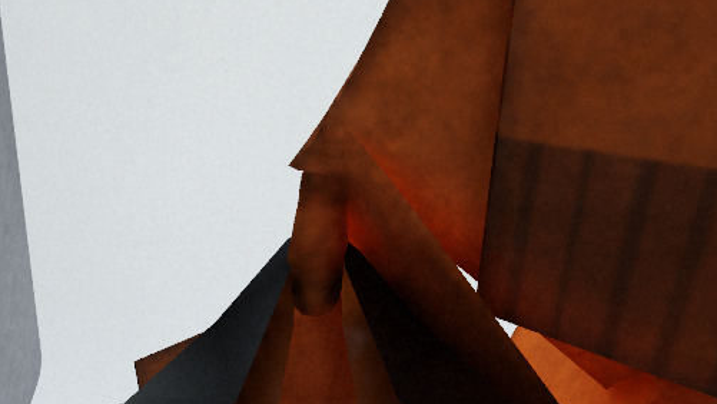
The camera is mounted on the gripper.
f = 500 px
Between the spot at pixel (686, 341) and the spot at pixel (29, 330), the greater distance from the camera belongs to the spot at pixel (29, 330).
The distance of the spot at pixel (464, 391) from the spot at pixel (29, 330) is about 31.3 inches.
Out of the spot at pixel (255, 290) and the spot at pixel (464, 391), the one further from the camera is the spot at pixel (255, 290).
A straight line from the spot at pixel (377, 390) to the spot at pixel (299, 268) would be 1.2 inches long.
The camera is separated from the spot at pixel (299, 268) by 4.3 inches.
Looking through the camera, the spot at pixel (377, 390) is about 3.5 inches away.
From the lens, the spot at pixel (628, 56) is about 2.6 inches away.
